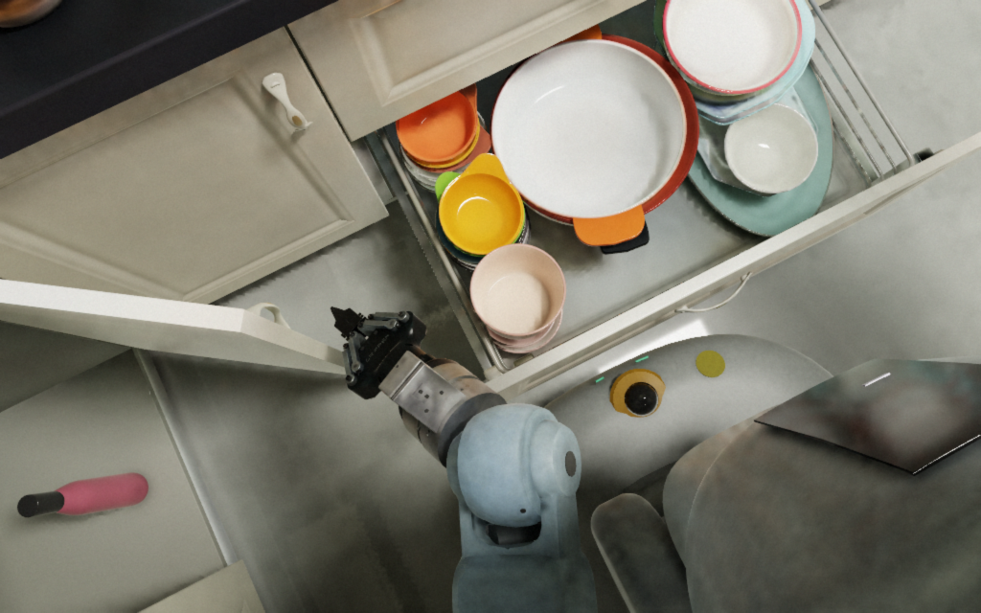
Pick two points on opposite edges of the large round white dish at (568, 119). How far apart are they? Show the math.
Real size ≈ 25.0 cm
Opposite edges: (513, 71), (663, 186)
Apparent size = √((663 − 513)² + (186 − 71)²) = 189 px
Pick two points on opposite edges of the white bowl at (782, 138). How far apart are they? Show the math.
Real size ≈ 12.7 cm
Opposite edges: (730, 170), (814, 131)
Apparent size = √((814 − 730)² + (170 − 131)²) = 93 px
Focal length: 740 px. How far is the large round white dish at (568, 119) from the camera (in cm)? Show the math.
Distance = focal length × real size / apparent size = 740 × 25.0 / 189 = 97.9 cm
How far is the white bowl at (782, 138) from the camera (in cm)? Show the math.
Distance = focal length × real size / apparent size = 740 × 12.7 / 93 = 101.1 cm
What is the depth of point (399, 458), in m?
1.221
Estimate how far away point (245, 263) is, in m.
1.087
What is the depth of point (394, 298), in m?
1.262
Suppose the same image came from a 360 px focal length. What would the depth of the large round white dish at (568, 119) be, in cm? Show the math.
Distance = focal length × real size / apparent size = 360 × 25.0 / 189 = 47.6 cm
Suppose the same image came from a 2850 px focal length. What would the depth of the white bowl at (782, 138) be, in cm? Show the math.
Distance = focal length × real size / apparent size = 2850 × 12.7 / 93 = 389.2 cm
